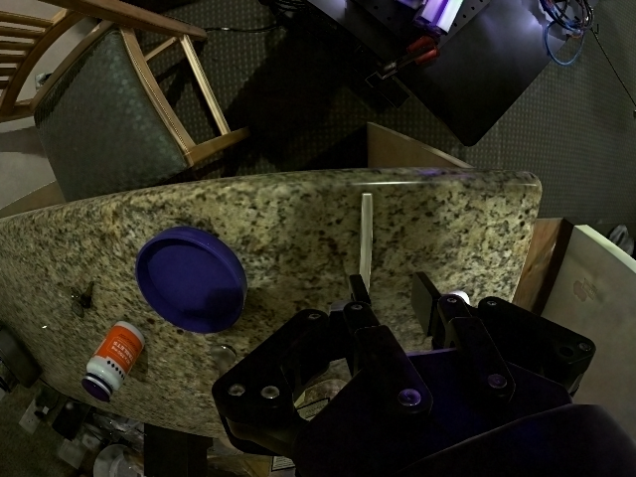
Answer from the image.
**Question:** Tell me the gap between the fingertips and the keys. (in meters) Just the number.
**Answer:** 0.407

**Question:** How far does the hand have to reach forward to get level with the surface at <361, 170> in meters? Just the number.
**Answer:** 0.092

**Question:** Tell the distance of the fingers tips to the white spoon at pixel <367, 258>. (in meters) Just the number.
**Answer:** 0.092

**Question:** Side of the surface at <213, 189> with respect to the end effector: left or right?
**Answer:** left

**Question:** To center the surface at <351, 177> on the gripper's axis, what sideways and vertical motion is required in meters?
**Answer:** left by 0.014, up by 0.060

